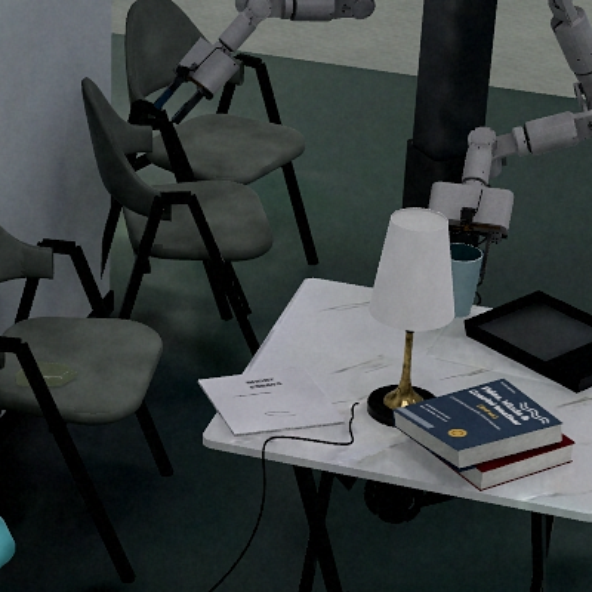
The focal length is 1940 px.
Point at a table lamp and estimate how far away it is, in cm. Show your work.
Pixel: (407, 259)
Edges: (373, 316), (452, 318)
Size in pixels = √((452 − 373)² + (318 − 316)²) = 79 px
True size ≈ 14.0 cm
Depth = focal length × true size / size in pixels = 1940 × 14.0 / 79 = 343.8 cm
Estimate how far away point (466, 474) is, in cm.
334.9
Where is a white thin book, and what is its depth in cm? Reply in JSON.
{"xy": [246, 400], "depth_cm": 355.8}
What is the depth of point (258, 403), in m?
3.550
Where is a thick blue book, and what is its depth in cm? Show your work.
Pixel: (453, 429)
Edges: (417, 443), (542, 408)
Size in pixels = √((542 − 417)² + (443 − 408)²) = 130 px
True size ≈ 23.5 cm
Depth = focal length × true size / size in pixels = 1940 × 23.5 / 130 = 350.7 cm
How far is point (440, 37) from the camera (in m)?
4.179
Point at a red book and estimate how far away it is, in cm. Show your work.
Pixel: (535, 458)
Edges: (461, 477), (572, 448)
Size in pixels = √((572 − 461)² + (477 − 448)²) = 115 px
True size ≈ 21.1 cm
Depth = focal length × true size / size in pixels = 1940 × 21.1 / 115 = 355.9 cm
